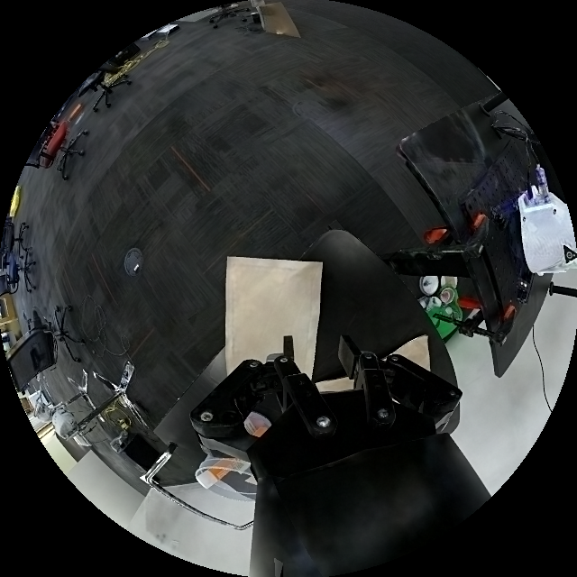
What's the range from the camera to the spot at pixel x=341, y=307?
22.3 cm
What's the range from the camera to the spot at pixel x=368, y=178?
112.7 cm
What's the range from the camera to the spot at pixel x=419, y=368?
10.0 cm
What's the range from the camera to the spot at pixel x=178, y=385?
132.5 cm
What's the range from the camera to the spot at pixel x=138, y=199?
116.7 cm
